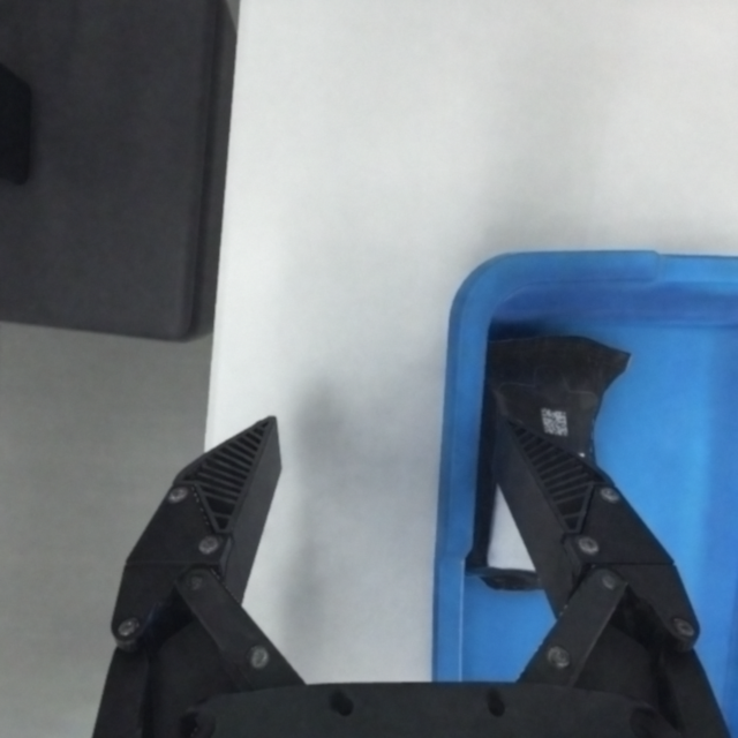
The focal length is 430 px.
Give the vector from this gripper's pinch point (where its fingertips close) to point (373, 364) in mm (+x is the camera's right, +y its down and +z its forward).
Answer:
(-5, -25, 45)

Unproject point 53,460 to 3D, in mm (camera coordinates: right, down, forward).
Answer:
(-705, 205, 962)

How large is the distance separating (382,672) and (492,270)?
24.4cm

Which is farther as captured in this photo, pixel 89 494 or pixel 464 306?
pixel 89 494

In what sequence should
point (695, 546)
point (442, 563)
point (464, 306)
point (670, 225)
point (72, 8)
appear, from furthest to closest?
point (72, 8) → point (695, 546) → point (670, 225) → point (442, 563) → point (464, 306)

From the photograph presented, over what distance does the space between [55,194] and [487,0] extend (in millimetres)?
692

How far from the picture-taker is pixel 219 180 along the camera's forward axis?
0.74 meters

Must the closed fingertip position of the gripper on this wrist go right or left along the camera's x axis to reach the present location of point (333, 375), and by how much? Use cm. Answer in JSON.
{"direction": "left", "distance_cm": 2.7}

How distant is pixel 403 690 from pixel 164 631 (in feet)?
0.20

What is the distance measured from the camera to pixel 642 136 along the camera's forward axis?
0.23 meters

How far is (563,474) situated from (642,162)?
196 mm

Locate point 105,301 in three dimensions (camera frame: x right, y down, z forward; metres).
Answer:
(-0.415, -0.106, 0.678)

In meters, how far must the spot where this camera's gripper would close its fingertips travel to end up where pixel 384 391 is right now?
0.05

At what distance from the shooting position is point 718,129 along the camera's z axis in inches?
9.28

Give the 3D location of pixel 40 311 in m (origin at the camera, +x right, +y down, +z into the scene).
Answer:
(-0.512, -0.089, 0.671)

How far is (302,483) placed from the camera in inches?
9.43

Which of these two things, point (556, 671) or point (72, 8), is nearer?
point (556, 671)

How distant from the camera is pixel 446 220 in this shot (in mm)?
229

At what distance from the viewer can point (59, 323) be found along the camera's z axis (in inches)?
26.87

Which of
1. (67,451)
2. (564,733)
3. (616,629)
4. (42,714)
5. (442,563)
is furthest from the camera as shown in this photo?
(42,714)

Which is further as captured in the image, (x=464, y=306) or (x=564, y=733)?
(x=464, y=306)

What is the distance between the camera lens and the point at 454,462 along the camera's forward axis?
163 millimetres

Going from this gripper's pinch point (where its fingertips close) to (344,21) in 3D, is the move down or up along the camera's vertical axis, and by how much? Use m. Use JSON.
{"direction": "up", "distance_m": 0.194}

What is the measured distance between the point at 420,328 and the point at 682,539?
20.8 cm

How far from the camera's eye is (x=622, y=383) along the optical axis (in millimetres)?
246

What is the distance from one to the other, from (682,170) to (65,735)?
62.14 inches

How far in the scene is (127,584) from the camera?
0.10 meters
